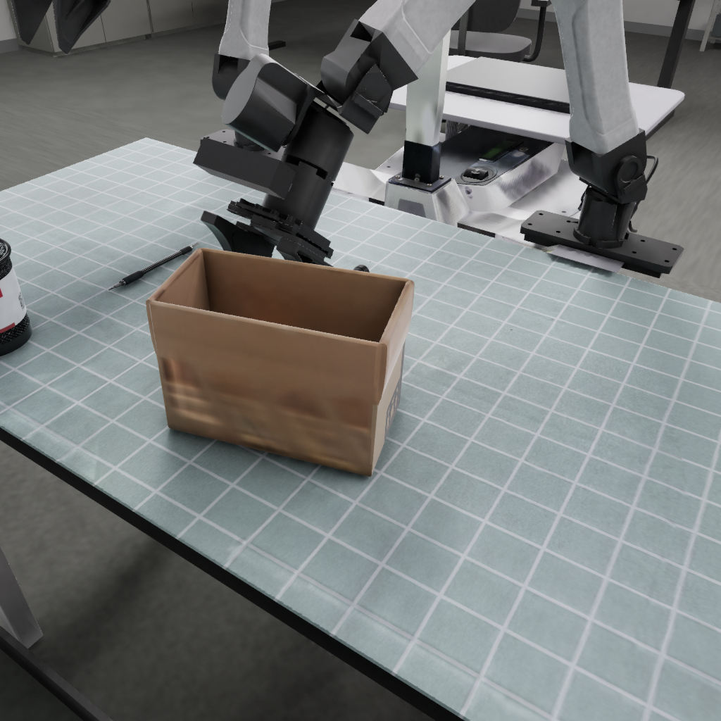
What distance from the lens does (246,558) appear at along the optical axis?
18.86 inches

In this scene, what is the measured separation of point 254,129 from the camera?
595mm

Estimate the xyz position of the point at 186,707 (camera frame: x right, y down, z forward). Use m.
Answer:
(-0.297, 0.591, 1.128)

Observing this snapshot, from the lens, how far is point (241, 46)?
101.4 centimetres

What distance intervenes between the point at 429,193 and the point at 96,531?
1005mm

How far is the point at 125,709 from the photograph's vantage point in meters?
1.124

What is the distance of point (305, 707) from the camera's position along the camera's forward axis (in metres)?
1.132

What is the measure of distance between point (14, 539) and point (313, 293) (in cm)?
116.3

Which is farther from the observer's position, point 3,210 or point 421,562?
point 3,210

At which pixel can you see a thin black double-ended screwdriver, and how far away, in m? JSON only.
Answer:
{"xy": [153, 266], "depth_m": 0.811}

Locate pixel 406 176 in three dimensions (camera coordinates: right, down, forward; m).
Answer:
(0.073, -0.291, 1.045)

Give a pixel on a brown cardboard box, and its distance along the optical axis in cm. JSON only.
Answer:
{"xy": [256, 322], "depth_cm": 48.8}

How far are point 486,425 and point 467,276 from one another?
0.898ft

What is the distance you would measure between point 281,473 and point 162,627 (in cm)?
86.6

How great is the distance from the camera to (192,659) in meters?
1.197

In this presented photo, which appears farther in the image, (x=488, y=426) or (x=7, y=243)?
(x=7, y=243)

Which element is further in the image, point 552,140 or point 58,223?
point 552,140

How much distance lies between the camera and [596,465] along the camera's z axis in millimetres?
561

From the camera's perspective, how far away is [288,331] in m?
0.482
